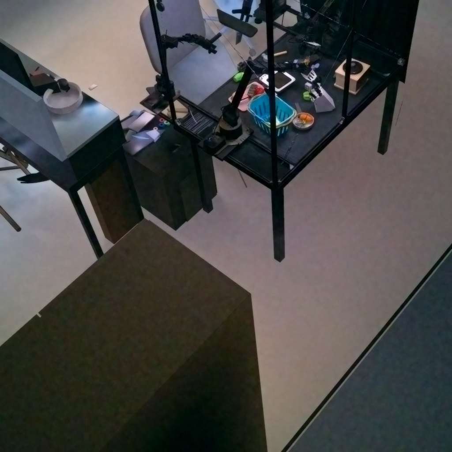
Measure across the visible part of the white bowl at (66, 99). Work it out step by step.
Actual size ≈ 20.8 cm
Edges: (47, 106), (80, 88)
Size in the image = √((80 − 47)² + (106 − 88)²) = 38 px
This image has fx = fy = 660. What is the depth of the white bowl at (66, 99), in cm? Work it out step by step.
Depth = focal length × actual size / size in the image = 660 × 20.8 / 38 = 361.3 cm
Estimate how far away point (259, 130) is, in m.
3.721
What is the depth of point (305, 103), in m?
3.819
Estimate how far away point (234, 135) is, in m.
3.620
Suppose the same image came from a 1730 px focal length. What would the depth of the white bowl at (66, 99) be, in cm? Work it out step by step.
Depth = focal length × actual size / size in the image = 1730 × 20.8 / 38 = 946.9 cm
